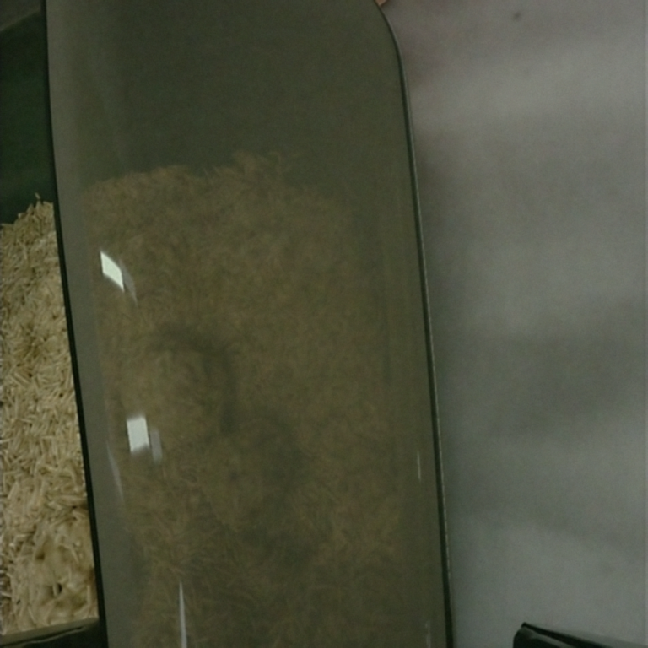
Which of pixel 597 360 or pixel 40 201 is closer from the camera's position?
pixel 597 360

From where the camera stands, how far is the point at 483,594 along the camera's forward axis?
125 mm

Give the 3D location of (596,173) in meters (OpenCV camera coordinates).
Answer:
(0.077, -0.043, 0.130)

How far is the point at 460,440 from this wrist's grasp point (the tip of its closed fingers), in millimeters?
69

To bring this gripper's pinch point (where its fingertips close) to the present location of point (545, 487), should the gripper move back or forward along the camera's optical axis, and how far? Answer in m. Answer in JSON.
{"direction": "forward", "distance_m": 0.044}

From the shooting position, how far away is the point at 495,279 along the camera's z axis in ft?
0.45

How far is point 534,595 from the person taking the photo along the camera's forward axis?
0.12 metres

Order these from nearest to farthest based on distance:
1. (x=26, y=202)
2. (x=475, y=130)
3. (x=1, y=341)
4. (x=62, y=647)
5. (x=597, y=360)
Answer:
1. (x=62, y=647)
2. (x=597, y=360)
3. (x=475, y=130)
4. (x=1, y=341)
5. (x=26, y=202)

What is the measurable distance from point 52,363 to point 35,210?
9.1 cm

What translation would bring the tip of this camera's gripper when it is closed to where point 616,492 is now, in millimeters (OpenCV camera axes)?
(74, -5, 38)

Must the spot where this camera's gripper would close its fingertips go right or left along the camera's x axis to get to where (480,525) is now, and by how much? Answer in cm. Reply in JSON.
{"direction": "right", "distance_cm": 4.3}

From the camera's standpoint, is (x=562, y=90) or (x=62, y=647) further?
(x=562, y=90)

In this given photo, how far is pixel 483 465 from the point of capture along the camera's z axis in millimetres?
130

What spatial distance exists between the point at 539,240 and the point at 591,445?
5.8 centimetres

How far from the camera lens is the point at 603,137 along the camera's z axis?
0.13 metres

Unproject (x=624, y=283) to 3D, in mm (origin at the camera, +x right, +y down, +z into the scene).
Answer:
(81, -11, 123)

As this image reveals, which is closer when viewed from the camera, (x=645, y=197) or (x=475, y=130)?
(x=645, y=197)

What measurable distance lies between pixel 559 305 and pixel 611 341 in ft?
0.05

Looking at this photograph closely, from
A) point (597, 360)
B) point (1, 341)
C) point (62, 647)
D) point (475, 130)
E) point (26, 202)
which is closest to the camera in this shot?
point (62, 647)

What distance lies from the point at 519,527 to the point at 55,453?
15.9cm

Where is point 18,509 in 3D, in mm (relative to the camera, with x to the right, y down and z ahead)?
(-115, 69, 172)

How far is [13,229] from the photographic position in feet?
0.74

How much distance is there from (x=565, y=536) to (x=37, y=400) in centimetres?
18.5

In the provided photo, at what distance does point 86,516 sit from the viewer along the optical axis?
15.8 cm

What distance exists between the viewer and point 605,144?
0.13 m

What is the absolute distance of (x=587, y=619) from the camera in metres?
0.12

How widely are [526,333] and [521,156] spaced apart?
55 millimetres
